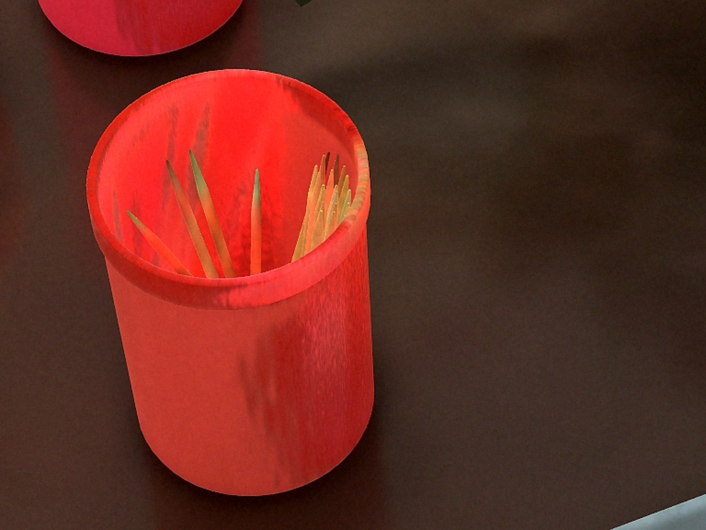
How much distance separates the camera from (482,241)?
726 mm

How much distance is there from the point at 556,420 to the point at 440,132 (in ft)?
0.250

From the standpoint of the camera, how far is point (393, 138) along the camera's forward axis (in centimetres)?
74.4

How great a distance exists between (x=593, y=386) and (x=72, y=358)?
0.334 ft

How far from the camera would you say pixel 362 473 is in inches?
27.26

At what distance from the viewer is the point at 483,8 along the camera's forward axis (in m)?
0.765

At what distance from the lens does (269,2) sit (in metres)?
0.770

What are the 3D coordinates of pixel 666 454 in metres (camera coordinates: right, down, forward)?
(0.059, 0.036, 0.691)

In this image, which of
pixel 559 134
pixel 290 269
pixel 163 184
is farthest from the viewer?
pixel 559 134

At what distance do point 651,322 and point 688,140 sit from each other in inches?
1.86

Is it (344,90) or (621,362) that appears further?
(344,90)

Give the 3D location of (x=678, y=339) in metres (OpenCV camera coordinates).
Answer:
(0.063, 0.014, 0.708)

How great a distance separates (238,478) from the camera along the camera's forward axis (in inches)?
26.93

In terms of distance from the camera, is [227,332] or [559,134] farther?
[559,134]

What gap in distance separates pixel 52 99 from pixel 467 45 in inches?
3.41

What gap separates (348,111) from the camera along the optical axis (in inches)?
29.50

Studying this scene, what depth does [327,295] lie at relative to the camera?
651mm
